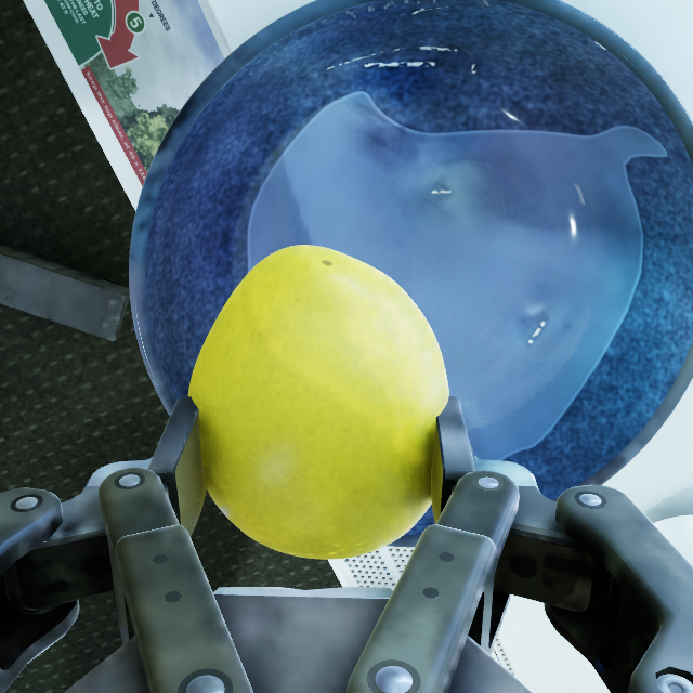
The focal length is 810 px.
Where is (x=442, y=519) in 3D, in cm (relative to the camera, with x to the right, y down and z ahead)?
(1.7, 3.1, 14.5)

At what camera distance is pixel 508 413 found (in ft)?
1.030

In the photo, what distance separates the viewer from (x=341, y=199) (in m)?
0.299

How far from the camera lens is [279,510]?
182 millimetres

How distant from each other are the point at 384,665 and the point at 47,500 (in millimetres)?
76

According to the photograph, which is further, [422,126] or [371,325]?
[422,126]

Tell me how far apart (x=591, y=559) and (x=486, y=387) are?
6.85 inches

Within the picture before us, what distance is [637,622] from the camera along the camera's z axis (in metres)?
0.130

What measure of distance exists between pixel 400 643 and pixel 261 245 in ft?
0.681

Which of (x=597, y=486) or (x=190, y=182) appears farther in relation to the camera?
(x=190, y=182)

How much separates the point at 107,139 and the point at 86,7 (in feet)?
0.228

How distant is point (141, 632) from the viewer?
114 millimetres

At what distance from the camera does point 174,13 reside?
1.432 feet

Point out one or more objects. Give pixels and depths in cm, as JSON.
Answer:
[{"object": "yellow lemon", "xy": [309, 327], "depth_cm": 17.8}]

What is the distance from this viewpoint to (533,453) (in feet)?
0.986

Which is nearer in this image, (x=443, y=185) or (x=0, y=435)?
(x=443, y=185)

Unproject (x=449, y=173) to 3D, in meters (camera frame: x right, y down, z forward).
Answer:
(0.038, -0.063, 0.297)

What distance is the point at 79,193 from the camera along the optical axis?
1.065 metres
